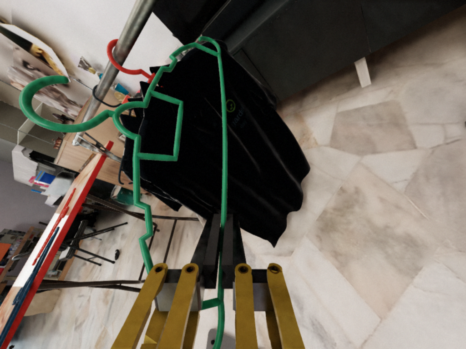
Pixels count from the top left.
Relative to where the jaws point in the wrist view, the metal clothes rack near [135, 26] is 0.243 metres up.
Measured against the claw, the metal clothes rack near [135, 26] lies left.
